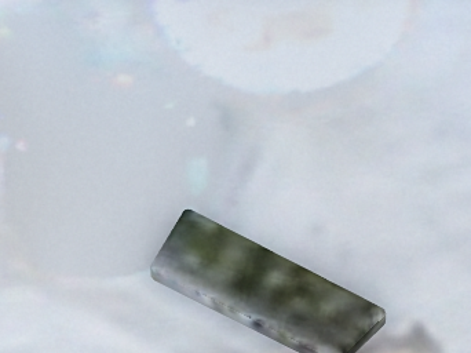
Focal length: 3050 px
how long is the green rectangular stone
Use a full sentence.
Taking its longest dimension, the green rectangular stone measures about 3.2 cm.
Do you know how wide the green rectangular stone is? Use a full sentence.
The green rectangular stone has a width of 1.1 cm.
